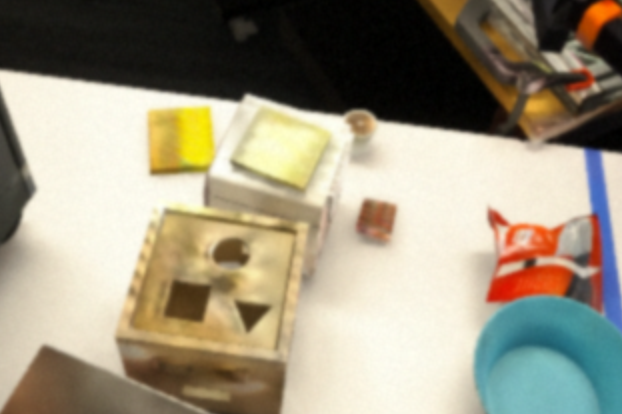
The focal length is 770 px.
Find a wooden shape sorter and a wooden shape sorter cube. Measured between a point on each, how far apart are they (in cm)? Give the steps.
Wooden shape sorter: pixel (269, 271), depth ≈ 69.8 cm
Wooden shape sorter cube: pixel (227, 373), depth ≈ 68.3 cm
Offset across the image ≈ 9.5 cm
Depth offset = 69.8 - 68.3 = 1.5 cm
Total distance = √(offset across the image² + depth offset²) = √(9.5² + 1.5²) = 9.6 cm
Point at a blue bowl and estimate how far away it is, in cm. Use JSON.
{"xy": [593, 401], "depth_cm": 81.5}
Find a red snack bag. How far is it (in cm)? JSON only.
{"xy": [561, 257], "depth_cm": 82.5}
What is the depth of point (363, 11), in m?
1.916
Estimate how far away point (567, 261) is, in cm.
82.4
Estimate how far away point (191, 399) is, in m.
0.730
